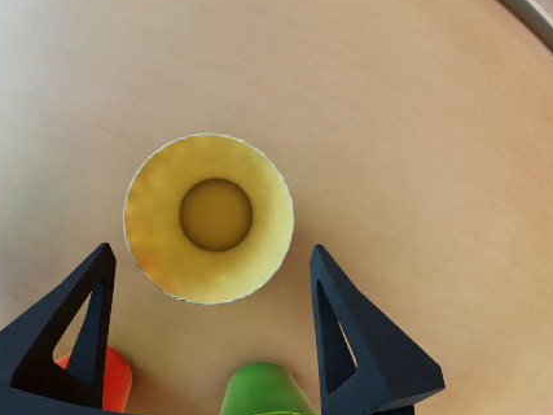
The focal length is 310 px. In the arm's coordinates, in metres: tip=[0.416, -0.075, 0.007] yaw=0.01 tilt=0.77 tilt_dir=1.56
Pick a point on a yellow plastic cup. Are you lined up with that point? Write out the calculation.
Yellow plastic cup: at (205, 241)
Where the gripper would land if lowered straight down: (217, 235)
Error right in the image ≈ -0.009 m
Error up in the image ≈ -0.004 m
Image right, in the arm's axes = (cos(yaw), sin(yaw)) = (cos(0.01), sin(0.01)) = (1.000, 0.010)
Image up, in the arm's axes = (-sin(yaw), cos(yaw)) = (-0.010, 1.000)
Move = error right × image right + error up × image up = -0.009 × (1.000, 0.010) + (-0.004) × (-0.010, 1.000) = (-0.009, -0.004) m
Goal = tip + move = (0.416, -0.075) + (-0.009, -0.004) = (0.407, -0.079) m
Distance to move = √((-0.009)² + (-0.004)²) = 0.010 m
Lined up (within 0.02 m)? 0.010 < 0.02, so yes
